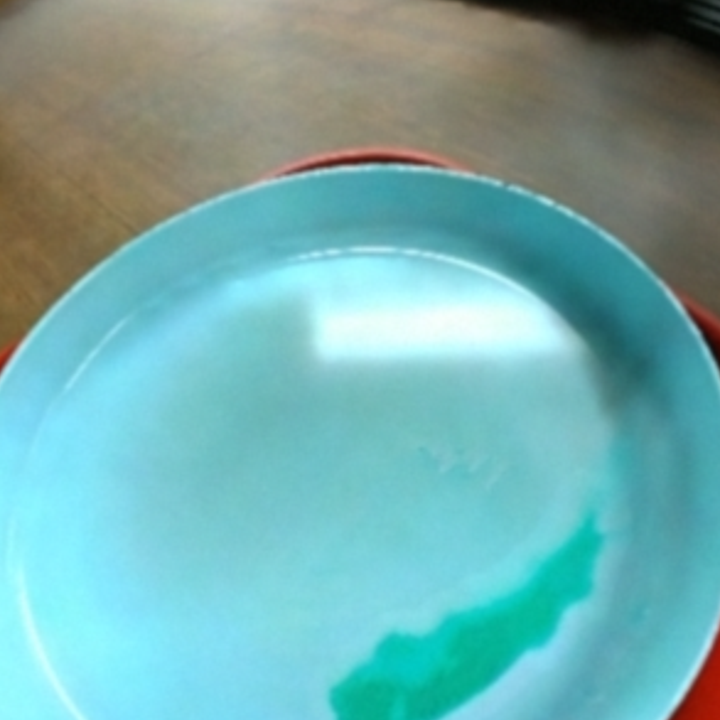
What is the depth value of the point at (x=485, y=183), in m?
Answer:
0.183 metres
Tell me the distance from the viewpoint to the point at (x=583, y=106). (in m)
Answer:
0.248 metres
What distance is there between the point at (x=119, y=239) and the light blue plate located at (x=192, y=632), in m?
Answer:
0.160 metres
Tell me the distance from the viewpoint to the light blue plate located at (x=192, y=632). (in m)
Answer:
0.134 metres
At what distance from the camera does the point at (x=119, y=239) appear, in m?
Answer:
0.241 metres
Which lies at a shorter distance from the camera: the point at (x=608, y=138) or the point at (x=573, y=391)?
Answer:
the point at (x=573, y=391)
